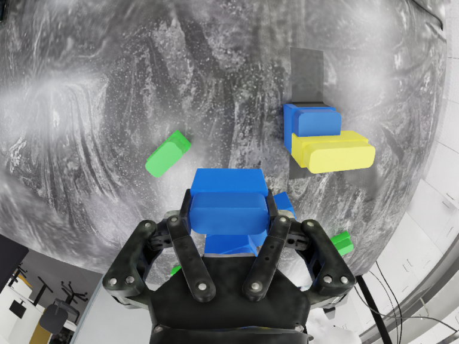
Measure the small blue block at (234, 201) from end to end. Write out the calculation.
Actual size ≈ 5.6 cm
Edges: (192, 201), (265, 201)
Apparent size = 265 − 192 = 73 px
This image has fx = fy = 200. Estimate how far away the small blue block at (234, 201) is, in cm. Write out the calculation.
Depth = focal length × actual size / apparent size = 200 × 5.6 / 73 = 15.3 cm
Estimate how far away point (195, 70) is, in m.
0.239
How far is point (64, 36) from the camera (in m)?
0.192
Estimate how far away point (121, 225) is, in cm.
36.3
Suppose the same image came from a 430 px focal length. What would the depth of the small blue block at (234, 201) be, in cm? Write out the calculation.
Depth = focal length × actual size / apparent size = 430 × 5.6 / 73 = 33.0 cm
